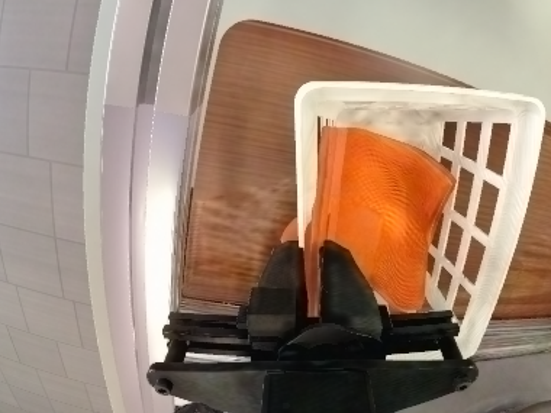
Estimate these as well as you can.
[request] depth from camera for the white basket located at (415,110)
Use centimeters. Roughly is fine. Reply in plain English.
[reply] Somewhere near 17 cm.
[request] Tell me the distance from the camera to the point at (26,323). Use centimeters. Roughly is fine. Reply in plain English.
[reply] Approximately 134 cm.
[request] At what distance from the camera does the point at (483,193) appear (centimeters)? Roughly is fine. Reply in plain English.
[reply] Estimated at 20 cm.
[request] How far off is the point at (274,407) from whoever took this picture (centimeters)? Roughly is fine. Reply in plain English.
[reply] Roughly 8 cm.
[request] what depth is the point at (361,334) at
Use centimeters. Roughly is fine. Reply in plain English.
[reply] Estimated at 9 cm.
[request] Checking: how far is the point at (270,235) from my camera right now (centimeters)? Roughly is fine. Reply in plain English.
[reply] About 21 cm.
